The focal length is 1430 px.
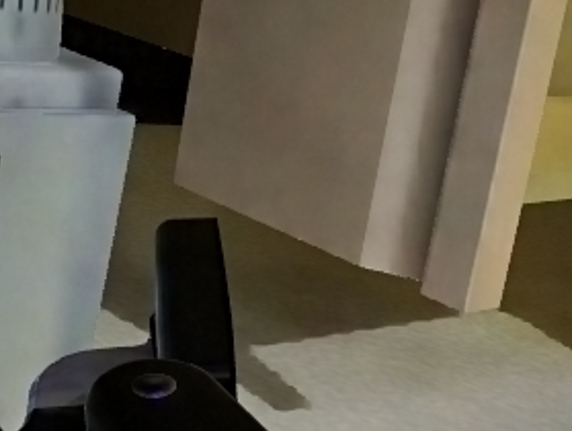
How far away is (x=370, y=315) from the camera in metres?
0.74

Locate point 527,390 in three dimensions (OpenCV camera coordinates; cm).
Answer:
(11.2, 8.2, 67.9)

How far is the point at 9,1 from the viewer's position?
395mm

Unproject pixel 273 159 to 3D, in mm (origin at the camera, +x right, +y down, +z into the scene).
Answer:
(-5, -21, 533)

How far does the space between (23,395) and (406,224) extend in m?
0.15

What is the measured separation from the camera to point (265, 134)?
1.757 ft

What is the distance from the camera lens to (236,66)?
0.54 m

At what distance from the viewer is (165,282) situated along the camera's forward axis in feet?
0.48

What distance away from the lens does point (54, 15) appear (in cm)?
41.3

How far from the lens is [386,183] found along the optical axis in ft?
1.64

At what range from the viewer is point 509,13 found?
1.497 feet

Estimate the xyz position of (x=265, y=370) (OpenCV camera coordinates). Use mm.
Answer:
(-9, 67, 623)

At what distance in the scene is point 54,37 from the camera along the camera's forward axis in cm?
41.5
